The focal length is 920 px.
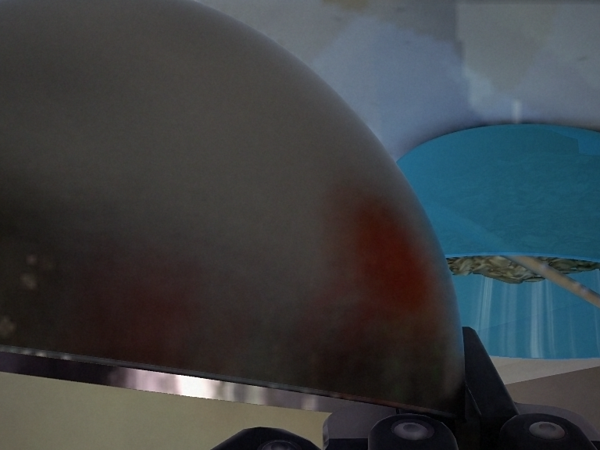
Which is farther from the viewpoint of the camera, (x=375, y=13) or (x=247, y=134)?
(x=375, y=13)

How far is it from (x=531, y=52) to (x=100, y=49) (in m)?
0.159

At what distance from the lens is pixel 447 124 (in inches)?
11.45

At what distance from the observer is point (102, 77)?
0.113 metres

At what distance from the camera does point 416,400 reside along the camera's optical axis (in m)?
0.118

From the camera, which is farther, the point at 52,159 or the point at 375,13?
the point at 375,13

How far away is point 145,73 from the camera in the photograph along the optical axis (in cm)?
11.5

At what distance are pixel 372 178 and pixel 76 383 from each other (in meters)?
0.514

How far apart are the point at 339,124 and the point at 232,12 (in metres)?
0.129

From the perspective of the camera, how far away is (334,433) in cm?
13.5

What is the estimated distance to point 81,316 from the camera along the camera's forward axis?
0.097 metres

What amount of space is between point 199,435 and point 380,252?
0.538m

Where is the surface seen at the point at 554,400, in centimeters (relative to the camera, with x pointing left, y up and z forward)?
(-21.5, -14.8, 78.2)

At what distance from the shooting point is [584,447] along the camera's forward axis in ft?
0.398

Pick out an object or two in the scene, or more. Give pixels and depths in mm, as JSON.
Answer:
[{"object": "spoon", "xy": [527, 264], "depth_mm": 310}]

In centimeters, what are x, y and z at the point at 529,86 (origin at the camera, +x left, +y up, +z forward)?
(-6.5, 4.0, 26.4)

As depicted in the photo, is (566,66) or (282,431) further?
(566,66)

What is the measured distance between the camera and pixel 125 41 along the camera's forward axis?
0.394ft
